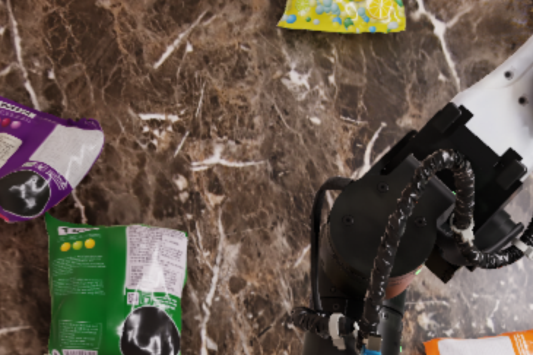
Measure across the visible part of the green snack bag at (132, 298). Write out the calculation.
Physical size ≈ 11.5 cm
Edge pixels: (49, 293), (180, 301)
Size in pixels = sqrt((180 - 49)^2 + (301 - 293)^2) = 131 px
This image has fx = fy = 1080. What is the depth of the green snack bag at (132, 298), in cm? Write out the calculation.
Distance from the camera = focal length * physical size / size in pixels = 1080 * 11.5 / 131 = 94.8 cm
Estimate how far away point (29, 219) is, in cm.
99.9
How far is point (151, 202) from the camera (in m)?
1.012
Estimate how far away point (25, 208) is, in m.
0.953
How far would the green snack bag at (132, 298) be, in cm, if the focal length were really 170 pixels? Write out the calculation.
Distance from the camera = focal length * physical size / size in pixels = 170 * 11.5 / 131 = 14.9 cm
